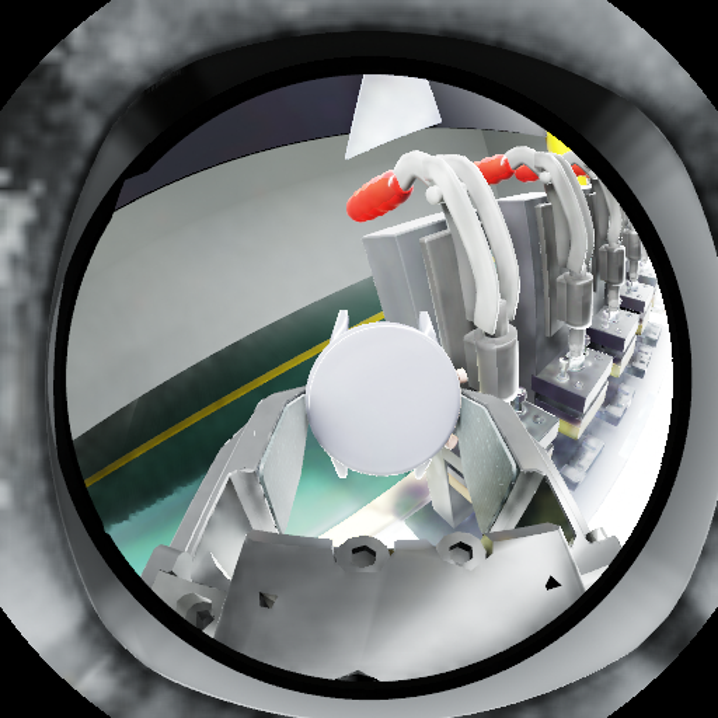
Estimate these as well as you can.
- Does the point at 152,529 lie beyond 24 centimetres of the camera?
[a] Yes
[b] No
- a
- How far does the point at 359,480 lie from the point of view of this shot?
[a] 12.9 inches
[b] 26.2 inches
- a
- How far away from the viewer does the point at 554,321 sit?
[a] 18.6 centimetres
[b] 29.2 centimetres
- a
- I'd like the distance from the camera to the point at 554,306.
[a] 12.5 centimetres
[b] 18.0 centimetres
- b
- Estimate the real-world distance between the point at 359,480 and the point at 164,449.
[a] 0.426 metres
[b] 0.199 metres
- a
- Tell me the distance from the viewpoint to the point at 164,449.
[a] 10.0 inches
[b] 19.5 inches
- b
